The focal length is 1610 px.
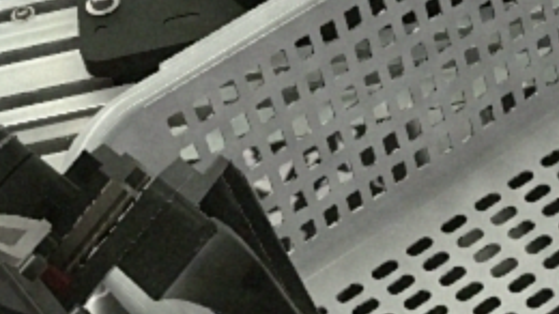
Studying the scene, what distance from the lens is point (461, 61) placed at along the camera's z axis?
0.586 meters

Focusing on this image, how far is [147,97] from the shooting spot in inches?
20.56

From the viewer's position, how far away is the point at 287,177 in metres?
0.631

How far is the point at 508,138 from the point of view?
0.612m

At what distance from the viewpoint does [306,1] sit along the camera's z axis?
542 millimetres

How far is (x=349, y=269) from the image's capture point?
0.581 metres

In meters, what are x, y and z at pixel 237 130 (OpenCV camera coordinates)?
(-0.017, -0.011, 0.656)

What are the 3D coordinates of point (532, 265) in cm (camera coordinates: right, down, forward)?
(8.9, 3.8, 56.8)

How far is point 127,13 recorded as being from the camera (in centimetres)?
69.6

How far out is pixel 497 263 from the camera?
1.876ft

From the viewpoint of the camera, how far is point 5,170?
376 millimetres
